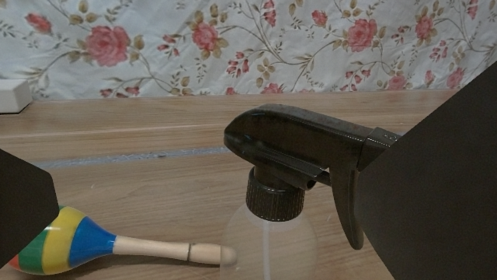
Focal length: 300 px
[request] I want to touch the spot at pixel column 167, row 267. How should I move, in my own frame? A rough figure will do.
[reply] 6 cm left, 16 cm down, 16 cm forward
[request] In gripper terms, how much left/right and up/down until the tool tip points at the spot at pixel column 268, row 217? A rough figure will do.
[reply] 2 cm right, 5 cm down
[request] What is the depth value of the spot at pixel column 258, row 204? A rough figure will do.
[reply] ~16 cm
[request] Calculate the end-effector-frame translation, excluding approach, that aligns the gripper with the spot at pixel column 258, row 204. A rough figure will do.
[reply] 2 cm right, 4 cm down
[request] How far does the spot at pixel column 268, row 217 lie from the point of view of this shot? A rough figure will do.
[reply] ~16 cm
